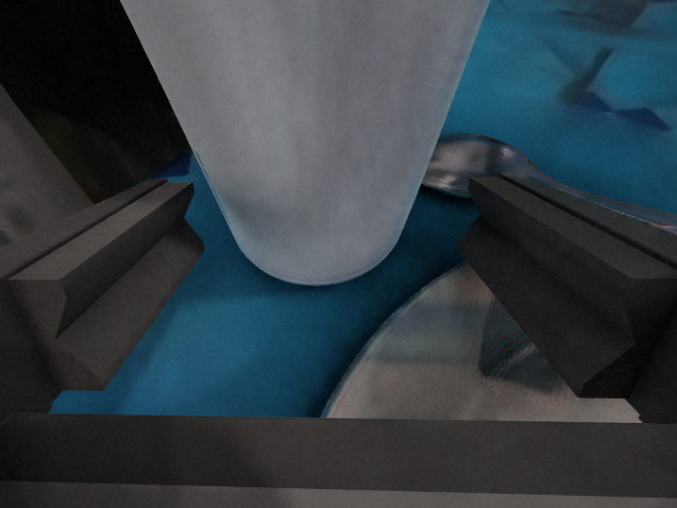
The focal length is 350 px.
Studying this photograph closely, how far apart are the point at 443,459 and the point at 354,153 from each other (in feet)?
0.209

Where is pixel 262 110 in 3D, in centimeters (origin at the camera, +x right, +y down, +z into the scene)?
(-1.5, -2.7, 6.6)

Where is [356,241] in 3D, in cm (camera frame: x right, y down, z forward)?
(0.5, -0.4, 10.6)

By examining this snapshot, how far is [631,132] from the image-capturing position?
0.188m

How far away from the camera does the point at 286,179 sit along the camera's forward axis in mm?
81

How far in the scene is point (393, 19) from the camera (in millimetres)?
56

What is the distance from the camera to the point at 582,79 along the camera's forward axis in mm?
216

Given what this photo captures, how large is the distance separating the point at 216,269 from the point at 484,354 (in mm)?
97

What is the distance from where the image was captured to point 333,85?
0.062 m

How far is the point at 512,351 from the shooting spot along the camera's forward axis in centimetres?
11.0

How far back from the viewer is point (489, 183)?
92 millimetres

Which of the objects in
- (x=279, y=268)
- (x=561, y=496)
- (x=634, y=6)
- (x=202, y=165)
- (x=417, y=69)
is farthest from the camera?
(x=634, y=6)

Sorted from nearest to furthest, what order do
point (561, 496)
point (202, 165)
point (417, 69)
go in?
1. point (561, 496)
2. point (417, 69)
3. point (202, 165)

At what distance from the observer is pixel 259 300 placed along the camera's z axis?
4.92 inches

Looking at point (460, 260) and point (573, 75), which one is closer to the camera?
point (460, 260)

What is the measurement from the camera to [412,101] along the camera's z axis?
0.072 metres

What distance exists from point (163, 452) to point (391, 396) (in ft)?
0.267

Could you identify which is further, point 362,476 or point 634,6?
point 634,6

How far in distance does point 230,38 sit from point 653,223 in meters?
0.163

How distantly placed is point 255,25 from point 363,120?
0.025 meters

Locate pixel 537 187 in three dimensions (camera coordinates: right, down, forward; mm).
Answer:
(45, -15, 85)

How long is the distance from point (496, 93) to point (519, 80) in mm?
21

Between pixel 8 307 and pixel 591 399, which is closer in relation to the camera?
pixel 8 307
